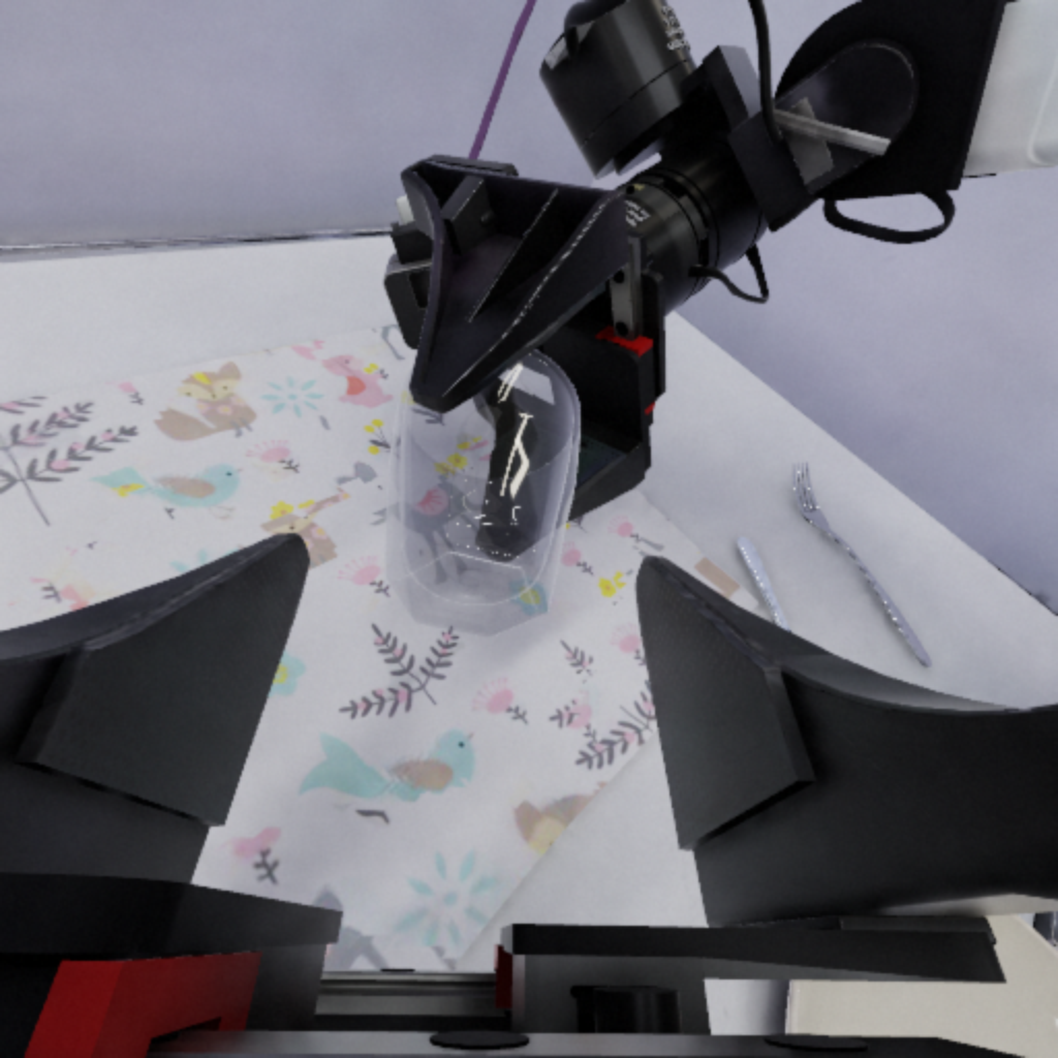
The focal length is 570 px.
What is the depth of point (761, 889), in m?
0.089
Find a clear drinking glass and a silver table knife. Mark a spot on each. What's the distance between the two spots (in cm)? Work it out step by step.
Clear drinking glass: at (496, 490), depth: about 14.4 cm
Silver table knife: at (753, 565), depth: about 42.3 cm
Difference across the image: about 17.8 cm
Depth difference = 42.3 - 14.4 = 27.9 cm
Straight-line distance = sqrt(difference across the image^2 + depth difference^2) = sqrt(17.8^2 + 27.9^2) = 33.1 cm
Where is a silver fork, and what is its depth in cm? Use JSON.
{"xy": [922, 656], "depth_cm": 43.0}
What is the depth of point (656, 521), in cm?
42.4
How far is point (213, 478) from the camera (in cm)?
31.8
